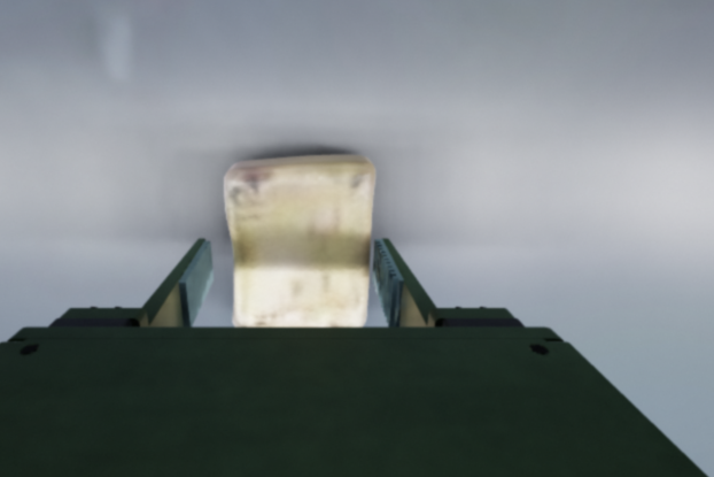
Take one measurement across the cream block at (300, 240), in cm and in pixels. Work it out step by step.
Actual size ≈ 7.1 cm
Edge pixels: (231, 240), (370, 240)
Size in the image = 370 − 231 = 139 px
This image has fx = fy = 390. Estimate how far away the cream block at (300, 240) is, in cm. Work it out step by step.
Distance from the camera = focal length × actual size / size in the image = 390 × 7.1 / 139 = 19.9 cm
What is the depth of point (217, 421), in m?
0.08
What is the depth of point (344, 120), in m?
0.20
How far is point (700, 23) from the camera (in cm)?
18.9
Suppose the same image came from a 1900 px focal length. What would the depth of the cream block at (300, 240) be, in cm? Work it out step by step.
Distance from the camera = focal length × actual size / size in the image = 1900 × 7.1 / 139 = 97.1 cm
